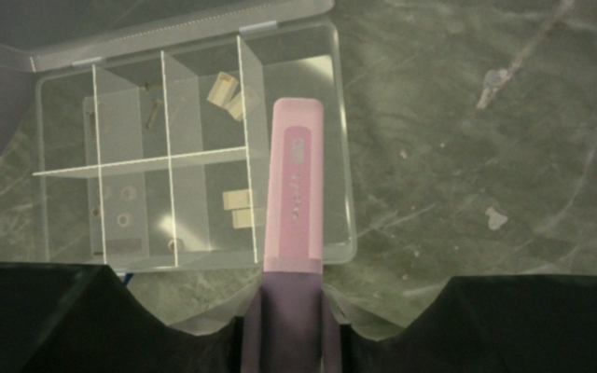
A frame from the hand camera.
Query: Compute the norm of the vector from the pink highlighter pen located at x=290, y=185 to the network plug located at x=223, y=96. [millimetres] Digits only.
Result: 109
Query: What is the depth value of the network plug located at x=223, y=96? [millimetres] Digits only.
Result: 218
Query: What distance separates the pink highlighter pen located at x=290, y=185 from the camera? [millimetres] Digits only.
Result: 138
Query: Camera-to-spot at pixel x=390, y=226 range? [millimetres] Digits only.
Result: 203
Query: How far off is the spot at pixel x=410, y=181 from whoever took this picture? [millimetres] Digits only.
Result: 202
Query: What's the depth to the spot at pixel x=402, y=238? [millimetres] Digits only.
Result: 202
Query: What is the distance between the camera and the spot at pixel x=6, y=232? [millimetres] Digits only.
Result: 267
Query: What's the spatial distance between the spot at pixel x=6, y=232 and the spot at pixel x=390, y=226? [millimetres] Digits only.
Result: 301
